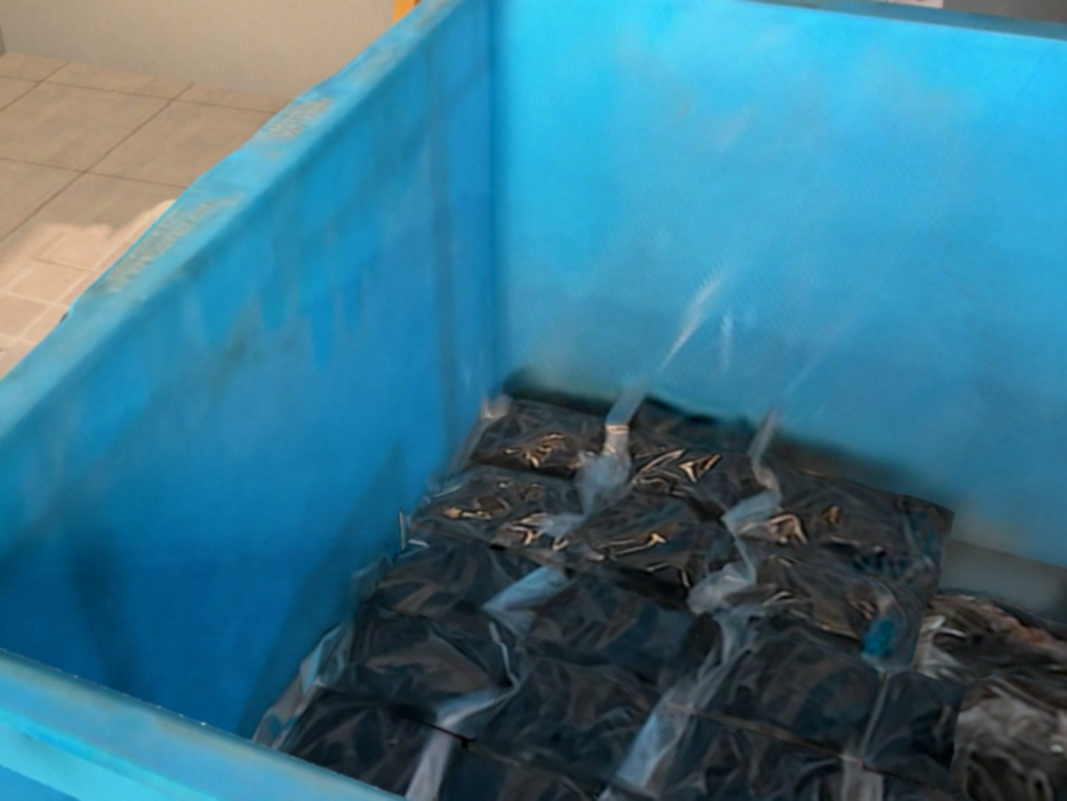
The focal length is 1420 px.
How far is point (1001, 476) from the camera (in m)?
0.620
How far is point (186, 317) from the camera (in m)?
0.439
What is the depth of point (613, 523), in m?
0.637
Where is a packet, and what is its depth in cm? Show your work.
Pixel: (807, 587)
Opposite edges: (719, 577), (919, 633)
Apparent size = sqrt((919 - 719)**2 + (633 - 577)**2) = 208 px
Physical size ~ 8.3 cm
Distance = focal length * physical size / apparent size = 1420 * 8.3 / 208 = 56.7 cm
